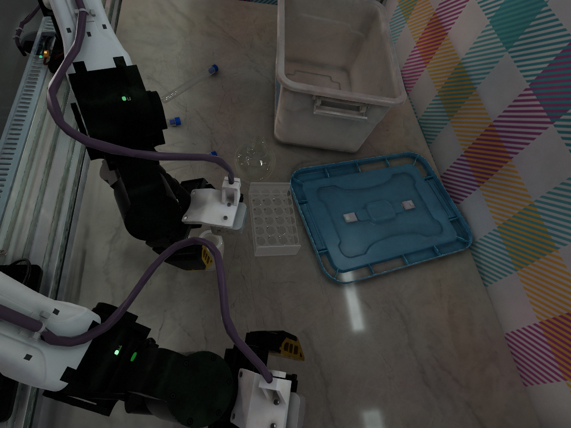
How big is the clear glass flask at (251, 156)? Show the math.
Actual span: about 7.8 cm
Edge pixels: (243, 143), (266, 179)
Span in the image = sqrt((266 - 243)^2 + (179 - 143)^2) = 43 px
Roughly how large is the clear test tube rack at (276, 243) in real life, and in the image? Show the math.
Actual span: about 13.6 cm
Edge pixels: (271, 182), (278, 255)
Span in the image = sqrt((278 - 271)^2 + (255 - 182)^2) = 73 px
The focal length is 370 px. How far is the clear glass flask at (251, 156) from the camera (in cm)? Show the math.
Depth = focal length * actual span / span in the image = 370 * 7.8 / 43 = 67.1 cm
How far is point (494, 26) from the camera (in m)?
0.682
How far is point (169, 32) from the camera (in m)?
0.876
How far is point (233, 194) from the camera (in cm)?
46.4
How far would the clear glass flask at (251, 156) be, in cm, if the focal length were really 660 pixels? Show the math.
Depth = focal length * actual span / span in the image = 660 * 7.8 / 43 = 119.7 cm
